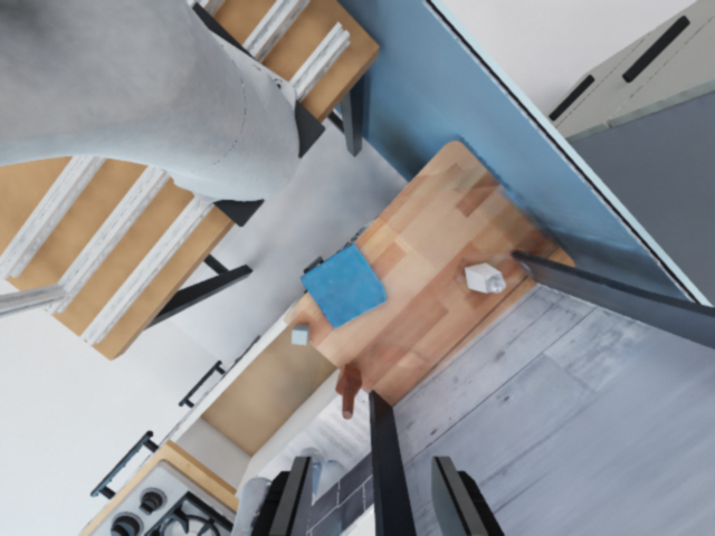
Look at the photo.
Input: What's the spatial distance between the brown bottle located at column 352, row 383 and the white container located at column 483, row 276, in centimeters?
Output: ~24.9 cm.
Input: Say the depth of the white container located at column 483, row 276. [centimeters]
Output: ~39.4 cm.
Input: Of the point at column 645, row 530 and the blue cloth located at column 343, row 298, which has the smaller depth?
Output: The point at column 645, row 530.
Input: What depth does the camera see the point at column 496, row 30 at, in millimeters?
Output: ~860 mm.
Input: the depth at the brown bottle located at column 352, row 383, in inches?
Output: ~16.9 in.
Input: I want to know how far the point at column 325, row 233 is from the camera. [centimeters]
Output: ~96.7 cm.
